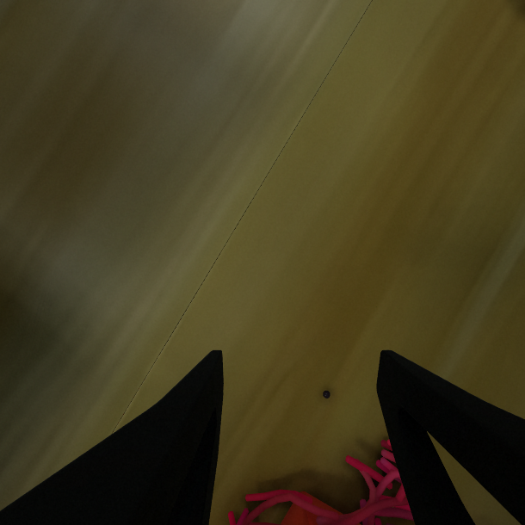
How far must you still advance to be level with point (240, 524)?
8 centimetres

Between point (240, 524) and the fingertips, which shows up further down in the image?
point (240, 524)

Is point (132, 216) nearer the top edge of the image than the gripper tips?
yes

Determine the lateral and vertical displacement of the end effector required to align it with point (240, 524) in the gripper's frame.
left 3 centimetres, down 20 centimetres

